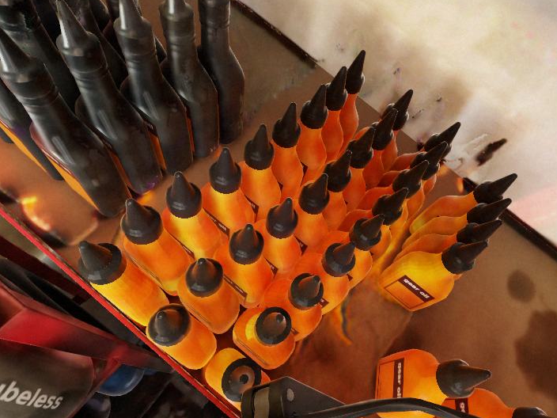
- Depth to the black bottle seen at x=131, y=133, please. I need it in inches. Tell me briefly.
- 12.6 inches, roughly.
- What is the distance between the camera and the point at x=282, y=293? I need it in inches. Tell me briefly.
- Approximately 11.3 inches.
- Between the point at x=282, y=175 and the point at x=244, y=53, what's closest to the camera? Answer in a sentence.
- That's the point at x=282, y=175.
- Can you tell how far the point at x=22, y=98 is from the camera? I need it in inches. Tell me briefly.
- 10.0 inches from the camera.
- Report the depth value at the point at x=122, y=222. I need it in inches. Tell me briefly.
- About 10.0 inches.
- If I drew a straight line from the point at x=282, y=293 to the black bottle seen at x=131, y=133, how long would it be? I need it in inches. Tell me briefly.
- Looks like 7.4 inches.
